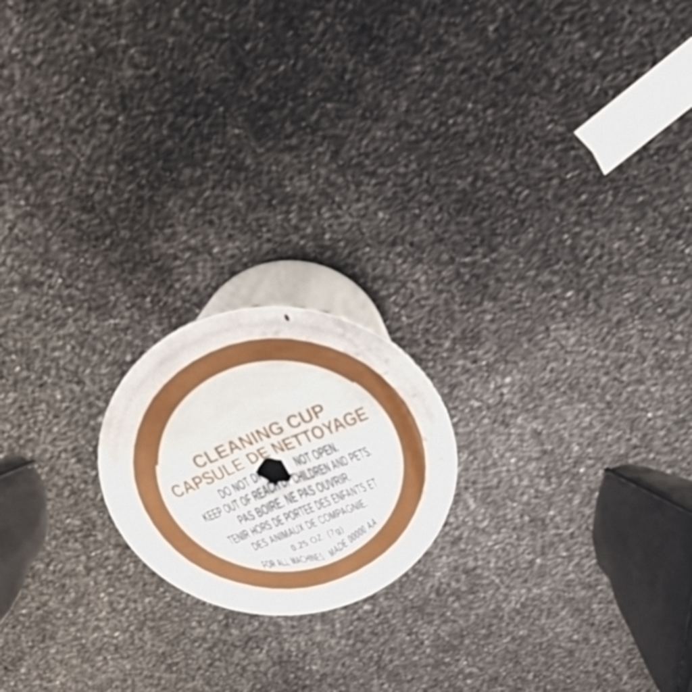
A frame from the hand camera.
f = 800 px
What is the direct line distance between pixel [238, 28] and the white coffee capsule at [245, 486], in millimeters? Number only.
75
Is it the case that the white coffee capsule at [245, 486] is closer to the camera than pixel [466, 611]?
yes
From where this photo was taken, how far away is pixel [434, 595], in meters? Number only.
0.180
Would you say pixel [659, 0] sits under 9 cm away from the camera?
no
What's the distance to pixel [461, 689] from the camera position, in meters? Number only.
0.192
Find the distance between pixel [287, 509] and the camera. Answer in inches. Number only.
4.6
